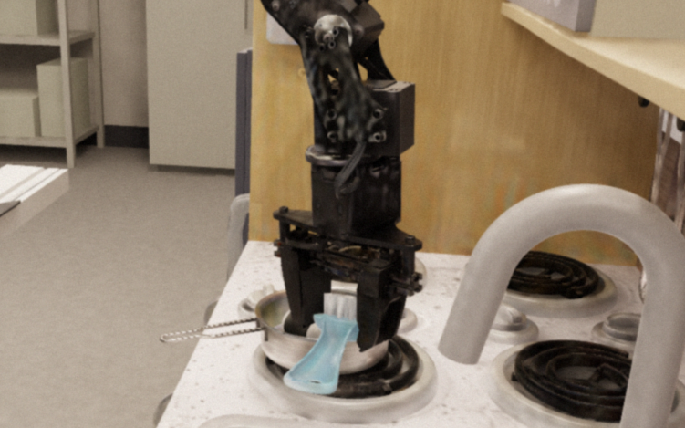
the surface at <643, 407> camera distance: 37.6 cm
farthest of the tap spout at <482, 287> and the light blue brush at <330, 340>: The light blue brush
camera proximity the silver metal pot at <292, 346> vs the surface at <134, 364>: The silver metal pot at <292, 346>
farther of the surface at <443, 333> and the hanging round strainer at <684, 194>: The hanging round strainer at <684, 194>
